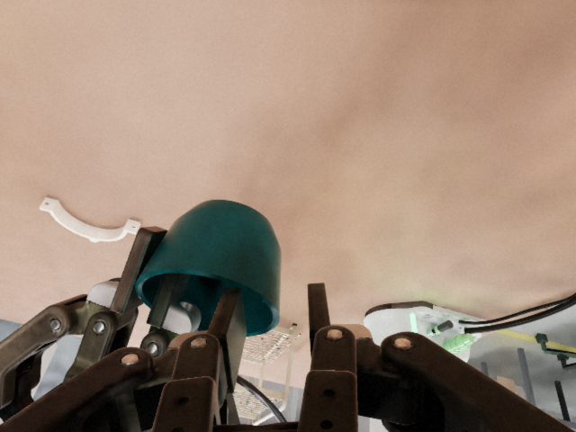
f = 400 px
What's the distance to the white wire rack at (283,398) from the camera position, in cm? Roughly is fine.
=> About 81 cm.
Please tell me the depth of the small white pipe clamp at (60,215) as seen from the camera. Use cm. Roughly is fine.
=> About 65 cm from the camera.
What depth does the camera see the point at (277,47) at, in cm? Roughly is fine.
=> Around 38 cm.
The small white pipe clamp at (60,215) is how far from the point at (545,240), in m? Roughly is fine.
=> roughly 0.73 m
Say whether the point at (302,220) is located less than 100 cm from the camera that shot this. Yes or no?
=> yes
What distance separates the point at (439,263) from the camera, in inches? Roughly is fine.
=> The depth is 25 in.
